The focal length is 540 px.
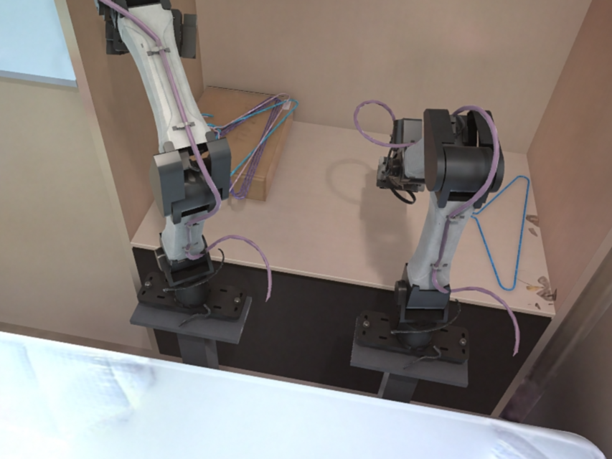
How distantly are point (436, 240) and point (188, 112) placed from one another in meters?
0.40

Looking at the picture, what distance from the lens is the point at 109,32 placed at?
84.5cm

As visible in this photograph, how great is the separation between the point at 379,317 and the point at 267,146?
55.4cm

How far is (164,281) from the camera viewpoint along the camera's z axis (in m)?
1.04

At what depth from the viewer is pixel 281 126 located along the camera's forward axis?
1.41 meters

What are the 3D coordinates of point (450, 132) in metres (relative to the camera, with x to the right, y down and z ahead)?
(0.197, -0.133, 0.738)

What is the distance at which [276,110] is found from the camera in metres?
1.46

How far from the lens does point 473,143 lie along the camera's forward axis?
78.3 cm

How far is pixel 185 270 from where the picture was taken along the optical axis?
0.97m

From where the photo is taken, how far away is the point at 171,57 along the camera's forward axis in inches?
25.78

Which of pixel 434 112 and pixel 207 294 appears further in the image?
pixel 207 294

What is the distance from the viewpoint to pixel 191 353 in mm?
1107

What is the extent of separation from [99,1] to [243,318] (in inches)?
23.64

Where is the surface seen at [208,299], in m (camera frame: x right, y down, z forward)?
(-0.184, 0.132, 1.020)

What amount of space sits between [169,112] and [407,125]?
20.46 inches

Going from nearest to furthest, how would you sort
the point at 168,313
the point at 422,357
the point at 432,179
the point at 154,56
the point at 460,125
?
1. the point at 154,56
2. the point at 432,179
3. the point at 460,125
4. the point at 422,357
5. the point at 168,313

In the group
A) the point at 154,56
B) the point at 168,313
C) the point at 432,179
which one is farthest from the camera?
the point at 168,313

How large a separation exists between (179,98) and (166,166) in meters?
0.08

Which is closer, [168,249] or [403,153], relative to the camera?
[168,249]

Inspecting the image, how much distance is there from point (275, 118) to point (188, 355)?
2.101 ft

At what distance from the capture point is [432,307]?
0.92 meters

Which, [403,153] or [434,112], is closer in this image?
[434,112]

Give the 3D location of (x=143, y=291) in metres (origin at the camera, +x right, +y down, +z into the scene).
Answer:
(-0.310, 0.118, 1.027)
